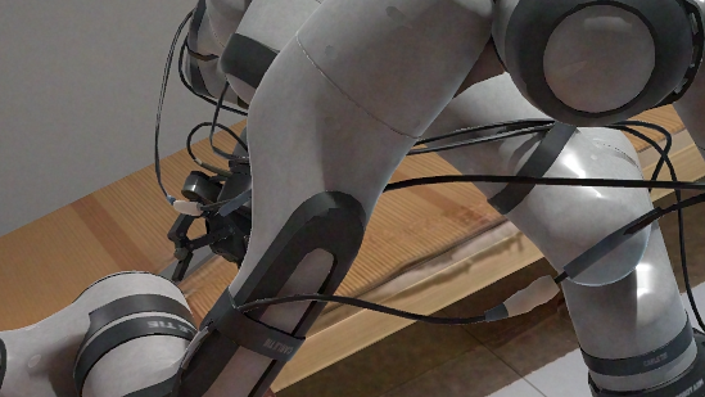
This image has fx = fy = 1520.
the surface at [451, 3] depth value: 3.2 feet
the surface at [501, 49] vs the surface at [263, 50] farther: the surface at [263, 50]
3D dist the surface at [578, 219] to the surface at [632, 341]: 0.6 feet
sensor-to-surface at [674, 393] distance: 4.9 feet
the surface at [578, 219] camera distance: 4.5 feet
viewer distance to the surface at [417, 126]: 3.3 feet
